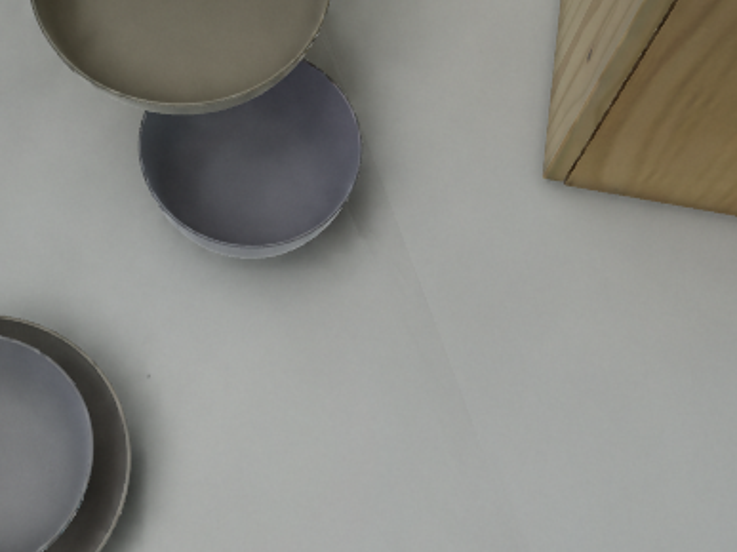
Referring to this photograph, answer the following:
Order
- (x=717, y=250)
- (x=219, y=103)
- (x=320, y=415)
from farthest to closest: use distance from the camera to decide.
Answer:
(x=717, y=250)
(x=320, y=415)
(x=219, y=103)

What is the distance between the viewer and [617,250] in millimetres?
1025

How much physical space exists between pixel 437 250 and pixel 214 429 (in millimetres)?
229

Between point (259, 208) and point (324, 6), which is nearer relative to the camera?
point (324, 6)

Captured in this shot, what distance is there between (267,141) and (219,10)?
12.3cm

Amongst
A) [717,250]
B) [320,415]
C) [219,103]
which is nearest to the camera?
[219,103]

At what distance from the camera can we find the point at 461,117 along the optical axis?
3.446ft

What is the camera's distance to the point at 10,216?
0.981m

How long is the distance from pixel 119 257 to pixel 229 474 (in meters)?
0.192

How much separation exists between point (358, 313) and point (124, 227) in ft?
0.646

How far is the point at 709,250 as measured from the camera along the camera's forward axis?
1.033m

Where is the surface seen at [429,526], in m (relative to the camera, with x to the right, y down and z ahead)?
(0.046, 0.187, 0.935)

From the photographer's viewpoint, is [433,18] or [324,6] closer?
[324,6]

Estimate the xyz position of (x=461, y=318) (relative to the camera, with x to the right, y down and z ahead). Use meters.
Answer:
(0.074, 0.034, 0.991)

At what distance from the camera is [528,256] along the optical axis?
1.015 m

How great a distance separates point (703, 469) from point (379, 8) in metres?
0.470

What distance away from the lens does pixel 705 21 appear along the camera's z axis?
2.582 feet

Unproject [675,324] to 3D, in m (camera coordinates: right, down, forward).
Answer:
(0.249, 0.039, 1.009)

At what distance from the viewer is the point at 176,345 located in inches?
37.83

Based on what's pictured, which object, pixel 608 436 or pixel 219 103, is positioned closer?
pixel 219 103

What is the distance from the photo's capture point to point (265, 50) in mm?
932

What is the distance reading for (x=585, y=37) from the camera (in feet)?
3.113

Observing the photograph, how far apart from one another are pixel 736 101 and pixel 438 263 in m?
0.267
